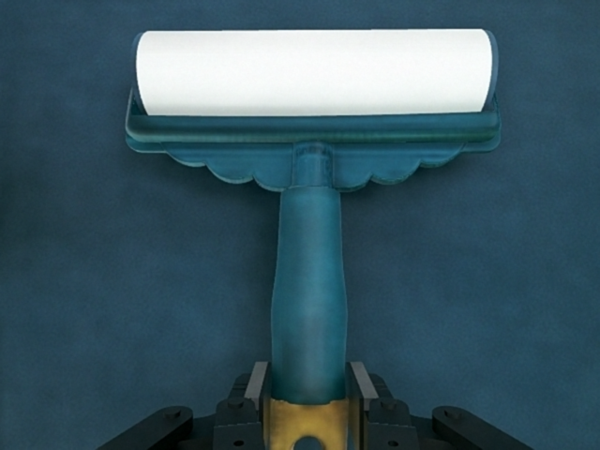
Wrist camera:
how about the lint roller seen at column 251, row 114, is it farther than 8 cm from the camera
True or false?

True

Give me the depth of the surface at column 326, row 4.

22.4 cm

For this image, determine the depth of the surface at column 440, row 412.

11.9 cm

